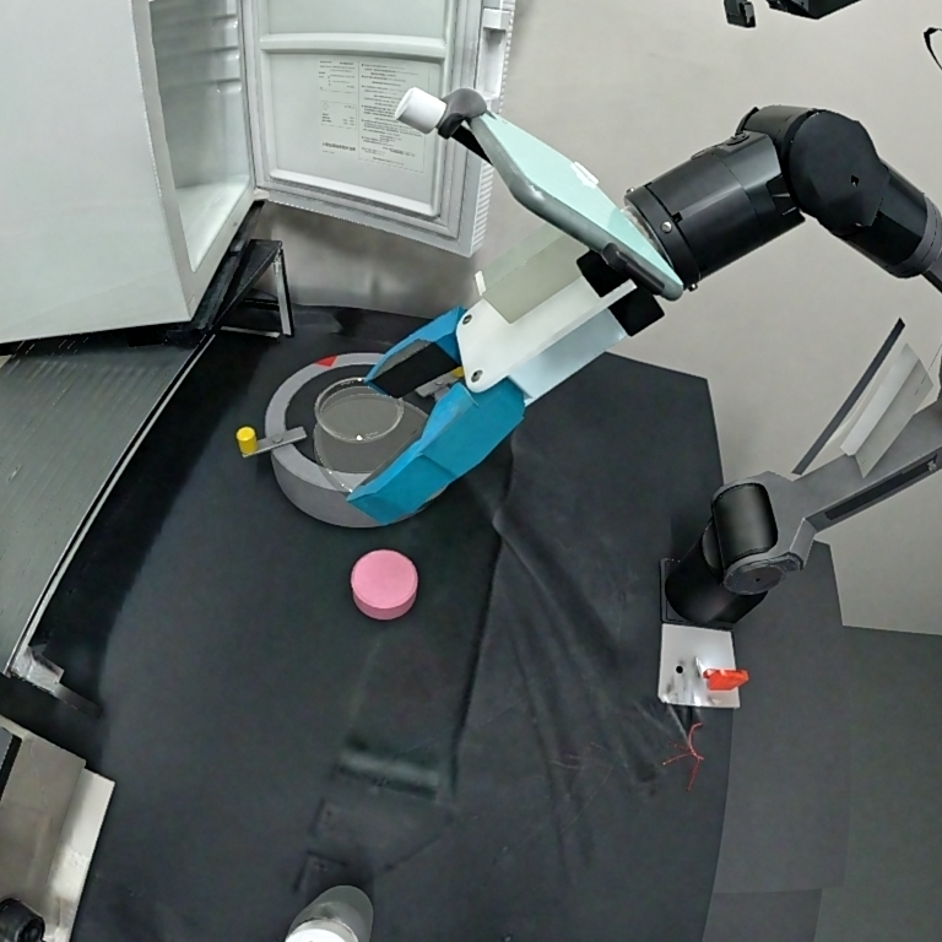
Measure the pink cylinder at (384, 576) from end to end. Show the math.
Physical size ≈ 6.6 cm
Opposite edges: (384, 551), (384, 619)
Size in the image = 619 − 551 = 68 px
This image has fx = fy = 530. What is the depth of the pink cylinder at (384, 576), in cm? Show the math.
Distance = focal length × physical size / size in the image = 530 × 6.6 / 68 = 51.4 cm
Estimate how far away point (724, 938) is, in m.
0.300
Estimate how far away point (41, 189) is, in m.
0.326
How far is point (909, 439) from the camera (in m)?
0.285
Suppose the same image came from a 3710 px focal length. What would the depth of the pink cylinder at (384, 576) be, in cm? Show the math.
Distance = focal length × physical size / size in the image = 3710 × 6.6 / 68 = 360.1 cm
